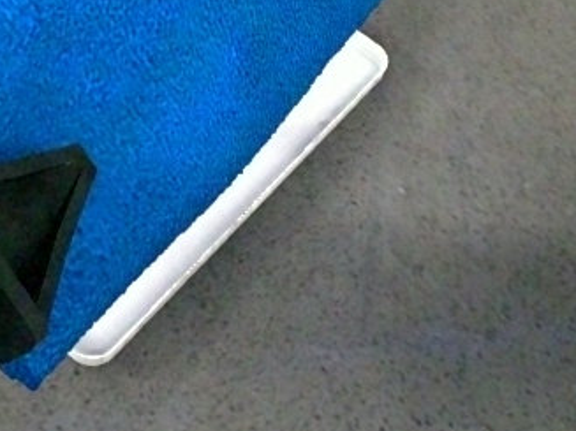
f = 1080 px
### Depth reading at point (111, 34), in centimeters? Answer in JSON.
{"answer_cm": 37}

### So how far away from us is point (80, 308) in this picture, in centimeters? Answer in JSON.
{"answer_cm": 36}

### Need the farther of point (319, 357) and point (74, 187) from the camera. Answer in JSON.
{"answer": "point (319, 357)"}

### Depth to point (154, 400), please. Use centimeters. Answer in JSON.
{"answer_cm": 47}

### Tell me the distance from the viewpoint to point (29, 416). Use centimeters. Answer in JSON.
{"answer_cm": 45}

